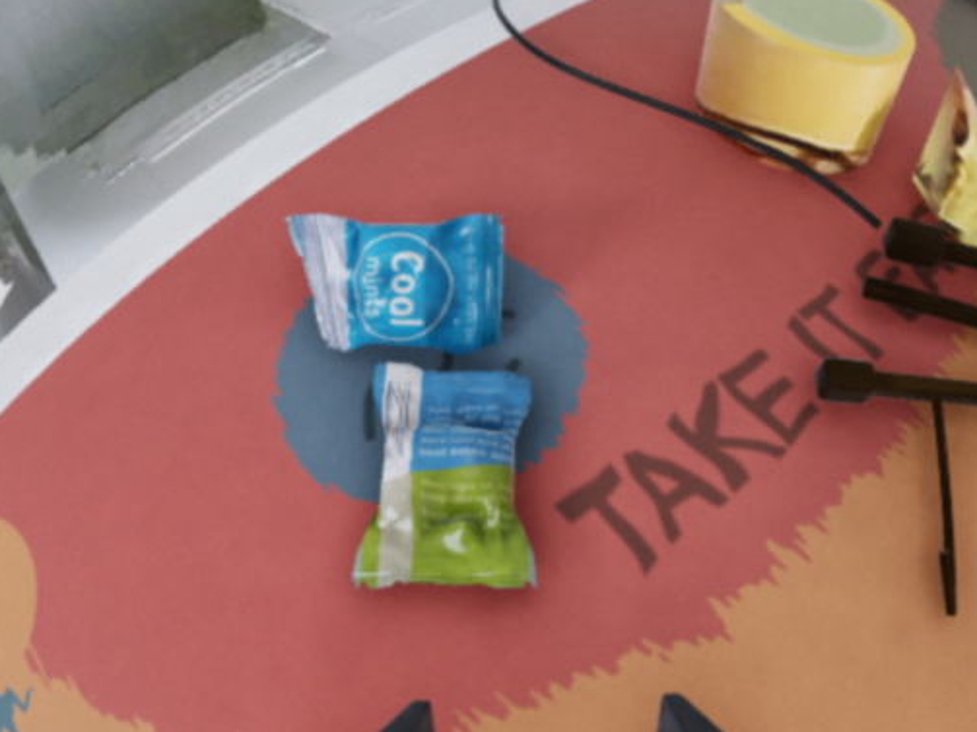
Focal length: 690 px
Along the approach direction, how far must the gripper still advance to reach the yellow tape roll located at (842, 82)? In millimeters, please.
about 138 millimeters
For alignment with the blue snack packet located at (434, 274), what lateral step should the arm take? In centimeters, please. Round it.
left 3 centimeters
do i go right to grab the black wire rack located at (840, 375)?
yes
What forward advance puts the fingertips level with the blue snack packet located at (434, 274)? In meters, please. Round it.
about 0.10 meters
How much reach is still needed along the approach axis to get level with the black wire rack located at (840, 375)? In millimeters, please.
about 86 millimeters
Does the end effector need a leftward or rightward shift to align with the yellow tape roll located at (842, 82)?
right
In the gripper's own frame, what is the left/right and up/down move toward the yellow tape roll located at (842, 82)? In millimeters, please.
right 98 millimeters, up 127 millimeters
